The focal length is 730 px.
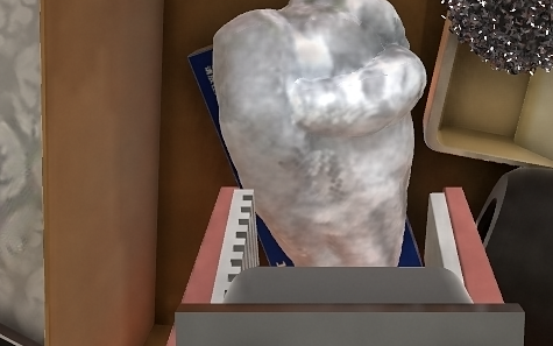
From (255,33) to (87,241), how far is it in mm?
72

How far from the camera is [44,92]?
0.159 metres

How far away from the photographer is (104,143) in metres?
0.203

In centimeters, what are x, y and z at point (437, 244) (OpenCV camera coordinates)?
(3.1, 1.4, 13.7)

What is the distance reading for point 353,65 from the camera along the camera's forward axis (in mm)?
202

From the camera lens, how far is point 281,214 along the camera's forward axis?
8.47 inches

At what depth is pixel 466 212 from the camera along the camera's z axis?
0.463ft

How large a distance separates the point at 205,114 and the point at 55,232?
0.333ft

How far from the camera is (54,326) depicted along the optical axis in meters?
0.179

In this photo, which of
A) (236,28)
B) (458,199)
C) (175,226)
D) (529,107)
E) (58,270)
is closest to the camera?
(458,199)

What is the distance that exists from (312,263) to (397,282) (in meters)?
0.160

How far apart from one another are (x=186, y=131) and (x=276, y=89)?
0.076 metres

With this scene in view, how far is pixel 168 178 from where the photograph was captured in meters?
0.274

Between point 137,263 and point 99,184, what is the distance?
0.197 ft

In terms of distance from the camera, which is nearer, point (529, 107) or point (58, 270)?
point (58, 270)

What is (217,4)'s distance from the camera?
0.830 ft

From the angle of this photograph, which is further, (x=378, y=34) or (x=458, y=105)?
(x=458, y=105)

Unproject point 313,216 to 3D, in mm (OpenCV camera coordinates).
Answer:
(11, 13, 215)

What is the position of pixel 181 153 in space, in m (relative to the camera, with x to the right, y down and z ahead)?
(-0.035, -0.007, 0.271)

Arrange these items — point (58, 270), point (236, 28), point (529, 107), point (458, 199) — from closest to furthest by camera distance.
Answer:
point (458, 199) < point (58, 270) < point (236, 28) < point (529, 107)

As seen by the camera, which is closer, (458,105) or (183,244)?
(458,105)

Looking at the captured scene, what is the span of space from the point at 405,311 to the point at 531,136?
0.209 metres

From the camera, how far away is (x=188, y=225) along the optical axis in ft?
0.915
